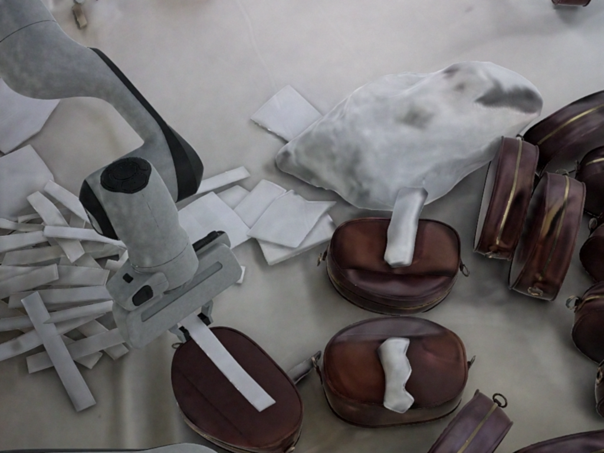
1. Across, is the brown pouch at column 422, row 276 bigger than 0.3 ft?
Yes
